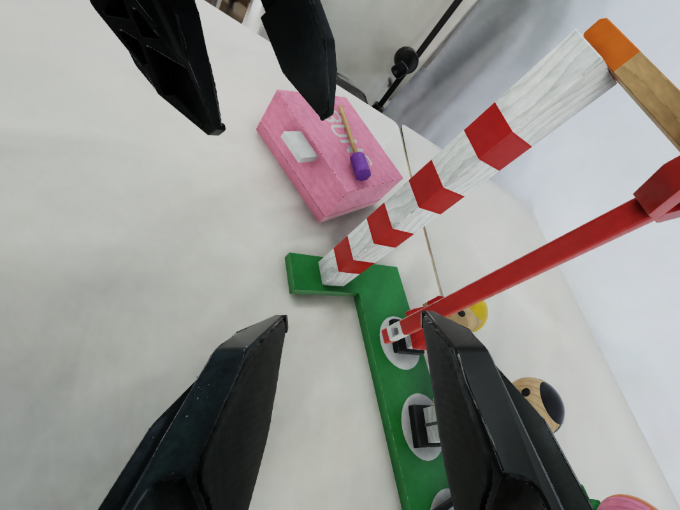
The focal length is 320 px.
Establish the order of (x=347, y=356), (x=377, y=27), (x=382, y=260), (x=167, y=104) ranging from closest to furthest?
(x=347, y=356) → (x=167, y=104) → (x=382, y=260) → (x=377, y=27)

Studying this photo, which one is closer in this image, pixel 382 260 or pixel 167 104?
pixel 167 104

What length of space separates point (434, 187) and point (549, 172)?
680 millimetres

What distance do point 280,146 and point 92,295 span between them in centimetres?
17.7

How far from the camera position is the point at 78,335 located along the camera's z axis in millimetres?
161

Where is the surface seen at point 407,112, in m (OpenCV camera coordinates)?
(0.254, -0.524, 1.172)

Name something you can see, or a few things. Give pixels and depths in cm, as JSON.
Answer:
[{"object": "bar", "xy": [652, 92], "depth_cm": 10.2}, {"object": "purple tipped stick", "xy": [362, 167], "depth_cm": 26.0}, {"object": "red hanger", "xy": [675, 195], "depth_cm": 8.9}]

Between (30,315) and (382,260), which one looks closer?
(30,315)

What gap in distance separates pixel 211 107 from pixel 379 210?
0.391ft

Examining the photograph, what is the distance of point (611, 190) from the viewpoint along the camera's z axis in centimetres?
57.3

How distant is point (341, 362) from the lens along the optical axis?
0.231m

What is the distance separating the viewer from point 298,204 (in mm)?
286

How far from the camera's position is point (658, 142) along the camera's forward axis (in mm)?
529

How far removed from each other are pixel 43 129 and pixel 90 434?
0.168 m

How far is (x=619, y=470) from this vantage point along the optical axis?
37.3 centimetres

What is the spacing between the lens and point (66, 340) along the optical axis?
158 millimetres

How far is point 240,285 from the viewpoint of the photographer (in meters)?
0.218

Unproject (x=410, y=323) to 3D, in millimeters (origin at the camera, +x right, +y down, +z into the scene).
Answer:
(41, 39, 182)
